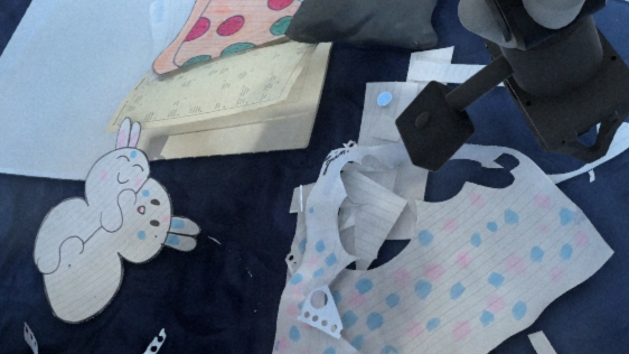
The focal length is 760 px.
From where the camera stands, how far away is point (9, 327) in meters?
0.743

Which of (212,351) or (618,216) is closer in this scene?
(618,216)

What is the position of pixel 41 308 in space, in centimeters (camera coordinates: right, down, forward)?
(-25.0, 12.0, 75.0)

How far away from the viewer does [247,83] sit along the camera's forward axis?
728 millimetres

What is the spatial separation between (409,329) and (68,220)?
0.378 metres

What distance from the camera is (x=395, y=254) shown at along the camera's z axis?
602mm

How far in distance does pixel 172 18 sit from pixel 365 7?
11.16 inches

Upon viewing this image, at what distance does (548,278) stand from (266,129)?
321 mm

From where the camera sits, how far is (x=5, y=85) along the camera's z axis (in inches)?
35.84

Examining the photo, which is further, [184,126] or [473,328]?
[184,126]

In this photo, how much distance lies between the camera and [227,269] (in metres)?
0.675

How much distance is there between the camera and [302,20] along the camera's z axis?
705 mm

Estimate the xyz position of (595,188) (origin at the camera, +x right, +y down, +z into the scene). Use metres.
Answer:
(0.208, 0.009, 0.549)

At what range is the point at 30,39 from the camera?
947 mm

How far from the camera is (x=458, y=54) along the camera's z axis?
679 millimetres

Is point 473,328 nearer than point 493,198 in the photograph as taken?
Yes

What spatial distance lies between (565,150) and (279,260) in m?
0.269
